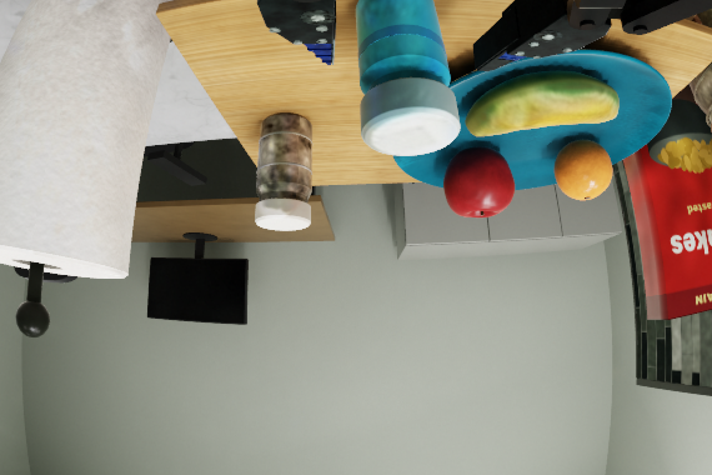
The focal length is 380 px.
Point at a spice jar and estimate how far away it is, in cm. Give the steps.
Location: (295, 156)
Endpoints: (258, 157), (311, 157)
Span in the image = 311 - 258 = 53 px
Actual span ≈ 4.1 cm
Distance = focal length · actual span / span in the image = 380 · 4.1 / 53 = 29.4 cm
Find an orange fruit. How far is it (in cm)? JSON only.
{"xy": [592, 171], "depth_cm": 29.0}
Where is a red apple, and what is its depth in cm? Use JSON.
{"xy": [486, 189], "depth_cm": 31.5}
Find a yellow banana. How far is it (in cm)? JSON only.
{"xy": [511, 105], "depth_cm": 22.1}
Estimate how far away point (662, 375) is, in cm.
39.8
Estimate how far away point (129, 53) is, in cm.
23.8
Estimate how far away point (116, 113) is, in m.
0.227
